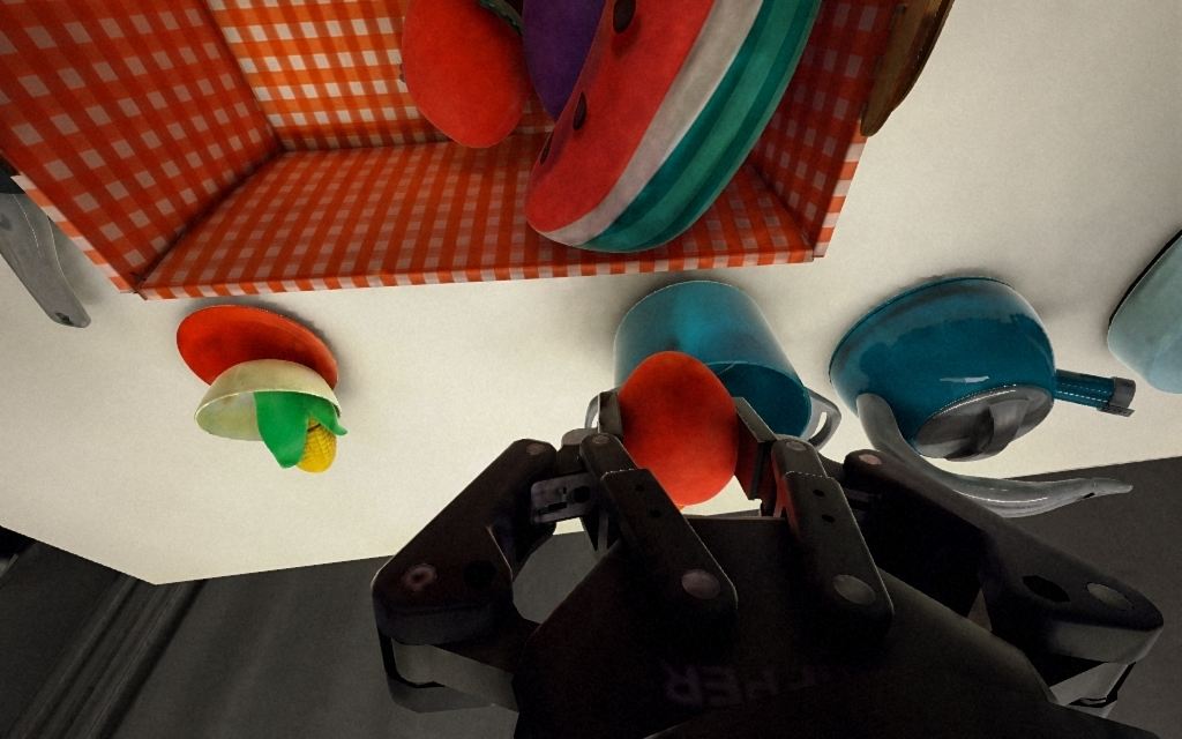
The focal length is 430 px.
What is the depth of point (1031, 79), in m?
0.205
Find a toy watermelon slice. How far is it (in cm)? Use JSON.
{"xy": [700, 72], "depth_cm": 9.8}
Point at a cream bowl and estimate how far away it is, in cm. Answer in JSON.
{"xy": [237, 388], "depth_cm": 26.6}
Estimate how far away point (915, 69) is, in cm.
9.6
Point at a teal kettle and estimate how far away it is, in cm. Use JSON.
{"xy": [895, 387], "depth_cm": 27.8}
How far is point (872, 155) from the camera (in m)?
0.228
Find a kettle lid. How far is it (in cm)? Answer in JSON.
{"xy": [984, 428], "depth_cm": 26.7}
